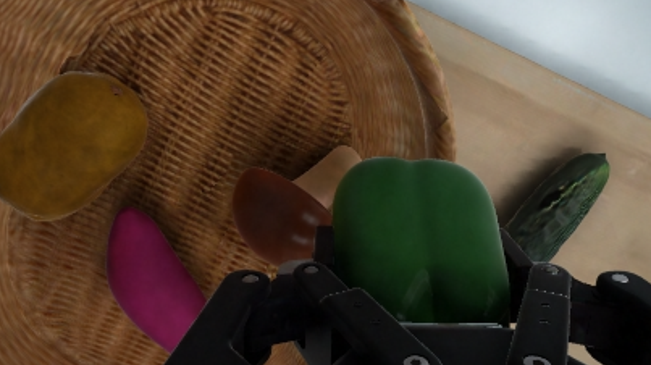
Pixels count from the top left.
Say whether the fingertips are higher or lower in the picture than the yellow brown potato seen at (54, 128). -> In the picture, the fingertips appear lower than the yellow brown potato seen at (54, 128).
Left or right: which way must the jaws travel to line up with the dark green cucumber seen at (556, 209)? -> I'm going with right.
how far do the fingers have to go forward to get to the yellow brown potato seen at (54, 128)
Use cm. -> Approximately 5.8 centimetres.
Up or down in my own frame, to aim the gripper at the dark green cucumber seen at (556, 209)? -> It's down in the gripper's frame.
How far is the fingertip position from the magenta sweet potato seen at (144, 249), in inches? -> About 6.7 inches straight-line.
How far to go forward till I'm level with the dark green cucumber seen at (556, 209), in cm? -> 10.1 centimetres along the approach axis.
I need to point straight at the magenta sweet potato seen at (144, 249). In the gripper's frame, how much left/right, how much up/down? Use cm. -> Shift 14.3 centimetres left and 3.9 centimetres down.
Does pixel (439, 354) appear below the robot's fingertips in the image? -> Yes.
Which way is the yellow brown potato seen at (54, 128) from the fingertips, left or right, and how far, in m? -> Something like 0.170 metres left.
